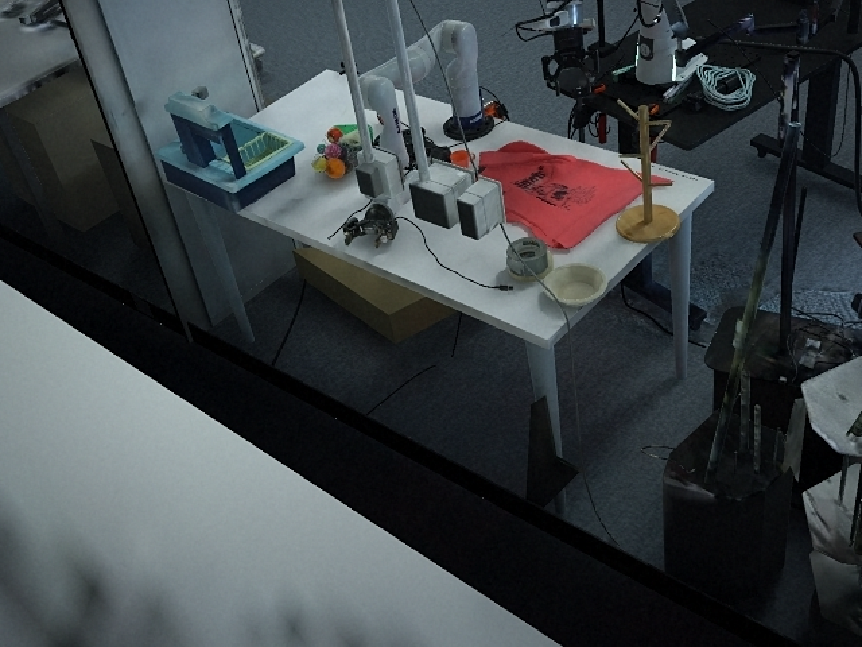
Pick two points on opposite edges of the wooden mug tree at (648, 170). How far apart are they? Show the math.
Real size ≈ 32.8 cm
Edge pixels: (647, 243), (649, 117)
Size in pixels = sqrt((649 - 647)^2 + (243 - 117)^2) = 126 px
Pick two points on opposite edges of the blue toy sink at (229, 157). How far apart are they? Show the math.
Real size ≈ 34.6 cm
Edge pixels: (175, 127), (278, 185)
Size in pixels = sqrt((278 - 175)^2 + (185 - 127)^2) = 118 px
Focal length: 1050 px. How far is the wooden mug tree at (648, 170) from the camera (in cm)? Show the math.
Depth = focal length * real size / size in pixels = 1050 * 32.8 / 126 = 273.3 cm
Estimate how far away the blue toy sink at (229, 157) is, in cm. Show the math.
Depth = focal length * real size / size in pixels = 1050 * 34.6 / 118 = 307.9 cm
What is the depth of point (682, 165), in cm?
427.1
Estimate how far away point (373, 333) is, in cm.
377.8
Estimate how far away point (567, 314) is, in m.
2.557
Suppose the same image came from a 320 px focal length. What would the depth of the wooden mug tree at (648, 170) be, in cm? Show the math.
Depth = focal length * real size / size in pixels = 320 * 32.8 / 126 = 83.3 cm
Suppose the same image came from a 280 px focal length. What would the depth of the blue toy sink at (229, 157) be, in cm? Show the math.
Depth = focal length * real size / size in pixels = 280 * 34.6 / 118 = 82.1 cm
